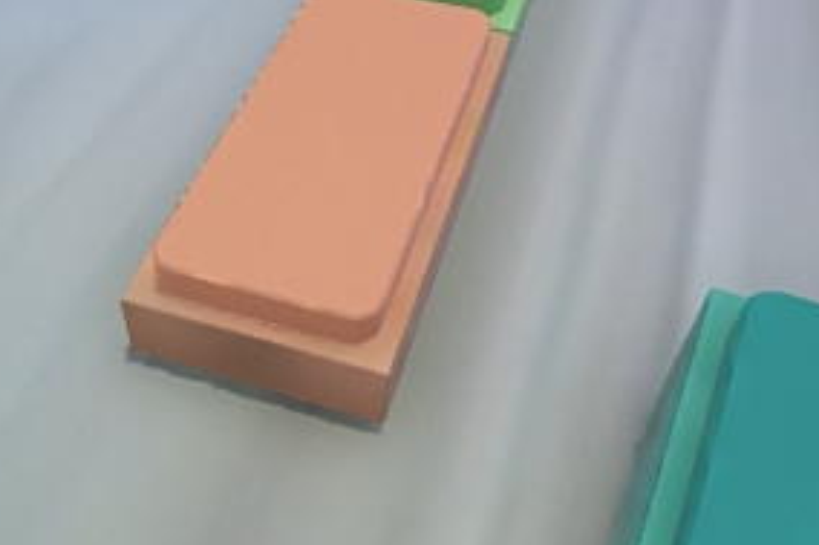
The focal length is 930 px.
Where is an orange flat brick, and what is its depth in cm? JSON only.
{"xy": [399, 125], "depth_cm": 11.5}
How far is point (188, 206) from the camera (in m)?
0.11
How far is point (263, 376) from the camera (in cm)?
10.5
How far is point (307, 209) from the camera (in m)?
0.11
